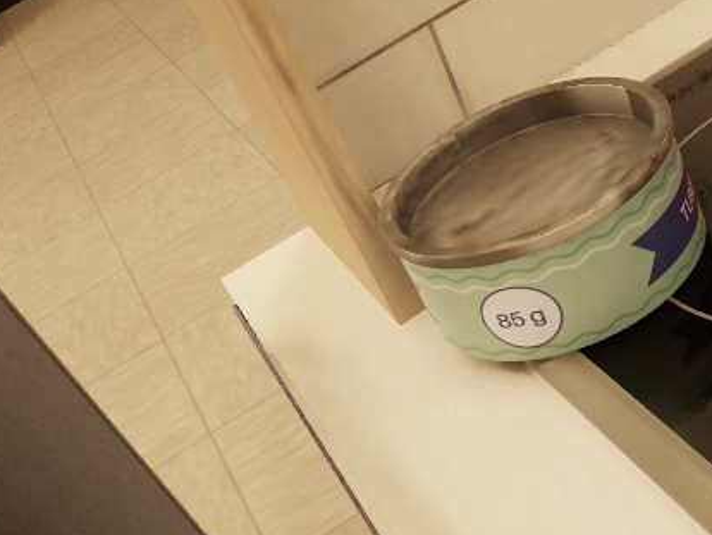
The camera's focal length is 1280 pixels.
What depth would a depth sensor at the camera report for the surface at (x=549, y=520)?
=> 23.3 cm.
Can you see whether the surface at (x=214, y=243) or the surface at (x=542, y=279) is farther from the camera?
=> The surface at (x=214, y=243).
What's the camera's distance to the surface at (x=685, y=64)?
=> 34.5 cm.
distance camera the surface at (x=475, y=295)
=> 26.1 cm.
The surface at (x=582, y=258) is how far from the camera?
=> 25.2 cm.
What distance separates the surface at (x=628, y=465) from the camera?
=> 23.6 cm.
